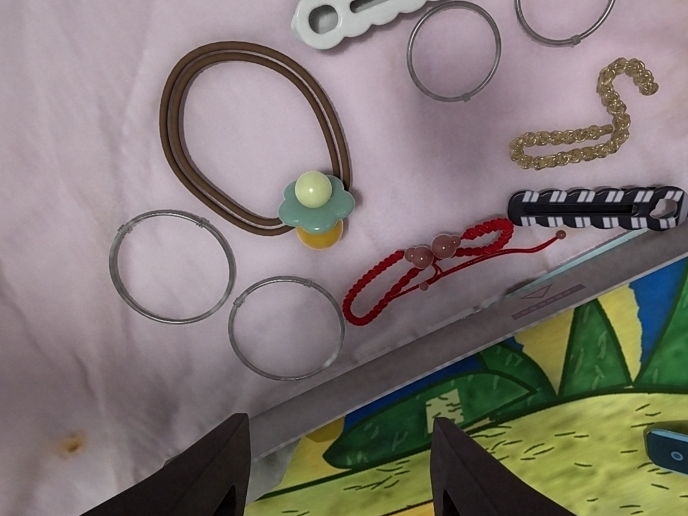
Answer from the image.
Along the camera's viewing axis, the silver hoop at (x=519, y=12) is 0.16 m out.
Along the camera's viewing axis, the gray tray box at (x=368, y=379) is 0.19 m out.
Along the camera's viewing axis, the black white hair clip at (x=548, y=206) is 0.19 m out.
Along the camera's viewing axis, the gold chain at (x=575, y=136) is 0.18 m out.
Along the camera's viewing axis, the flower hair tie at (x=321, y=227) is 0.16 m out.
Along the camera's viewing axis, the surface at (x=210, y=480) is 0.08 m out.
